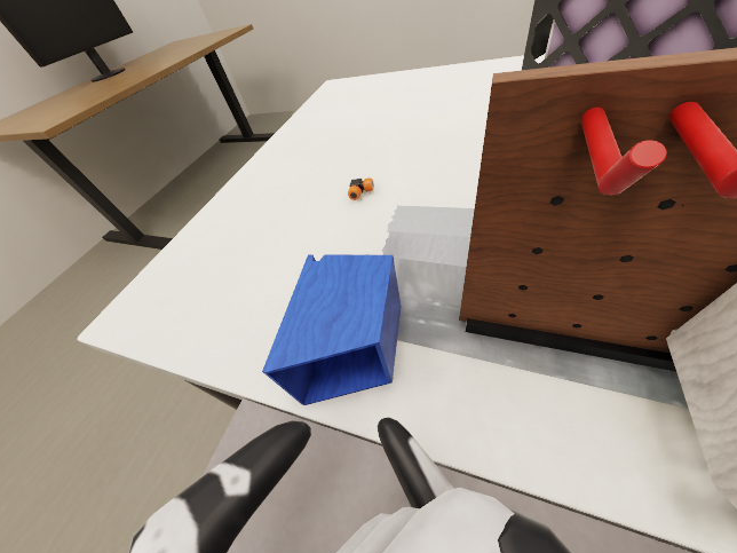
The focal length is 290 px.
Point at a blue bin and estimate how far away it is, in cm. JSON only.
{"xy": [333, 331], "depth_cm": 18.5}
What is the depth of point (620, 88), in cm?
10.1
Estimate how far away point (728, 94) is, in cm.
9.3
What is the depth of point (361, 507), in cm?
18.3
